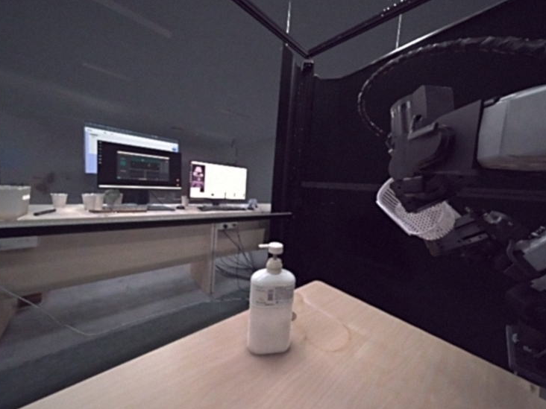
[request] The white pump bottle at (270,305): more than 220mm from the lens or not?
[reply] yep
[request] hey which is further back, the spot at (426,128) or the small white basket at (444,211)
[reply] the small white basket at (444,211)
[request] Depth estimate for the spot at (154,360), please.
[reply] 415mm
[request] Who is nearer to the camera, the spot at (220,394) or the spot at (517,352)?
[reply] the spot at (220,394)
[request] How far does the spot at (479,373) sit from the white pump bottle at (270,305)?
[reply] 478mm
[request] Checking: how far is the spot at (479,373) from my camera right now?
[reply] 431mm
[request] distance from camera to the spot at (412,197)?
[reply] 338mm
